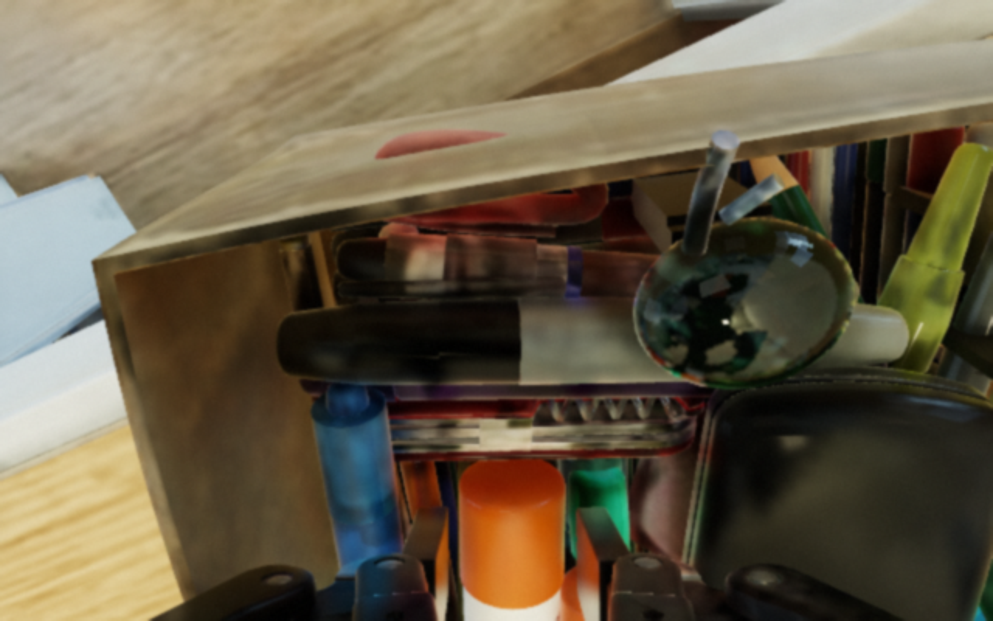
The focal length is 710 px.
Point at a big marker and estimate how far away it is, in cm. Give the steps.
Pixel: (460, 334)
Opposite edges: (479, 299), (481, 383)
Apparent size = sqrt((481 - 479)^2 + (383 - 299)^2) = 84 px
True size: about 1.7 cm
Depth = focal length * true size / apparent size = 710 * 1.7 / 84 = 14.4 cm
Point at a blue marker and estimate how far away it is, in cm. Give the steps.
Pixel: (366, 525)
Opposite edges: (321, 477), (393, 465)
Apparent size = sqrt((393 - 321)^2 + (477 - 465)^2) = 73 px
True size: about 1.6 cm
Depth = focal length * true size / apparent size = 710 * 1.6 / 73 = 15.6 cm
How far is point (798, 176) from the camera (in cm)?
19.6
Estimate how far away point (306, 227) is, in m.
0.102
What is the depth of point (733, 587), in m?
0.119
